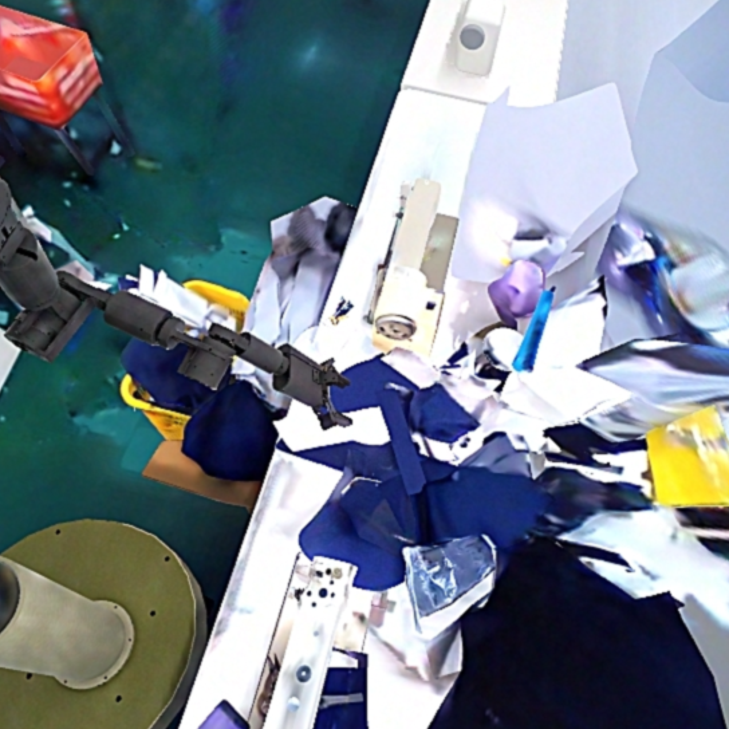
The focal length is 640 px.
Query: What's the distance to the yellow packet at pixel (x=689, y=477) from the camera position? Reply in plain English.
Result: I'd estimate 146 centimeters.
Query: What distance is the surface at (x=479, y=213) from the camera at? Reply in plain English.
Result: Roughly 181 centimeters from the viewpoint.
Query: From where this photo was taken, how far away is the surface at (x=354, y=471)? Reply in plain English.
Result: Somewhere near 151 centimeters.
Query: i need the depth for the surface at (x=93, y=539)
Reply in plain English.
Result: Somewhere near 177 centimeters.
Query: what is distance of the surface at (x=517, y=117) to the camera
Reply in plain English.
Result: I'd say 196 centimeters.
Query: Which object, the surface at (x=674, y=310) or the surface at (x=276, y=353), has more distance to the camera? Reply in plain English.
Result: I'd go with the surface at (x=674, y=310).
Query: What's the z-distance of the surface at (x=548, y=562) from the camera? Reply in plain English.
Result: About 141 centimeters from the camera.
